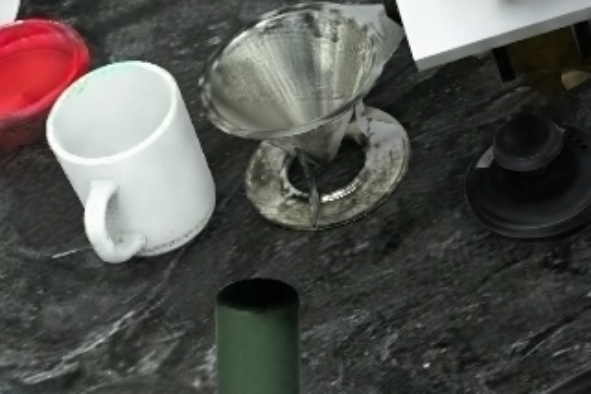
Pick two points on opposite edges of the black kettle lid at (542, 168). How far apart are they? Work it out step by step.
True span: about 6.9 cm
Edge pixels: (517, 242), (558, 123)
Span in pixels = sqrt((558 - 517)^2 + (242 - 123)^2) = 126 px
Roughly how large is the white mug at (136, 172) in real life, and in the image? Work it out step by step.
True span: about 11.5 cm
Edge pixels: (95, 70), (168, 251)
Span in pixels = sqrt((168 - 95)^2 + (251 - 70)^2) = 195 px
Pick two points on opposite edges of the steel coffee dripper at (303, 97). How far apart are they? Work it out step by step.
True span: about 13.2 cm
Edge pixels: (300, 3), (308, 231)
Span in pixels = sqrt((308 - 300)^2 + (231 - 3)^2) = 228 px
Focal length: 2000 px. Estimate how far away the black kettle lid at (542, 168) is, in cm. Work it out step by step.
Distance from the camera = focal length * true span / span in pixels = 2000 * 6.9 / 126 = 109.5 cm
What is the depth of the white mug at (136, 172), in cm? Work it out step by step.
Distance from the camera = focal length * true span / span in pixels = 2000 * 11.5 / 195 = 117.9 cm
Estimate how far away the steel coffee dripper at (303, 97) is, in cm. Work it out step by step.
Distance from the camera = focal length * true span / span in pixels = 2000 * 13.2 / 228 = 115.8 cm
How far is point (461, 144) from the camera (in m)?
1.156
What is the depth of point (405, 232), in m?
1.123
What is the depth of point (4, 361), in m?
1.161
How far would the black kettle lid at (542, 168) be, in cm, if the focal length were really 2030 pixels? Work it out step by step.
Distance from the camera = focal length * true span / span in pixels = 2030 * 6.9 / 126 = 111.2 cm
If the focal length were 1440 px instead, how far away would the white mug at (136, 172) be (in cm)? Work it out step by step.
Distance from the camera = focal length * true span / span in pixels = 1440 * 11.5 / 195 = 84.9 cm
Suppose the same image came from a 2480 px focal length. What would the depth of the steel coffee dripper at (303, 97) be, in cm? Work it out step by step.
Distance from the camera = focal length * true span / span in pixels = 2480 * 13.2 / 228 = 143.6 cm
